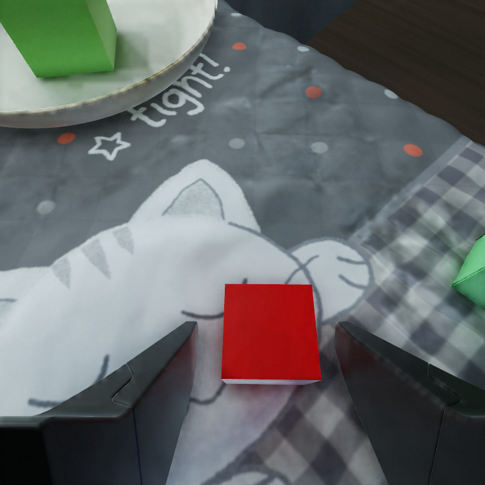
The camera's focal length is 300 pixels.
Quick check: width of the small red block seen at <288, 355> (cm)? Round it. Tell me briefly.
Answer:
I'd estimate 3 centimeters.
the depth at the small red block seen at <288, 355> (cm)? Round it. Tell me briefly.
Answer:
Approximately 9 centimeters.
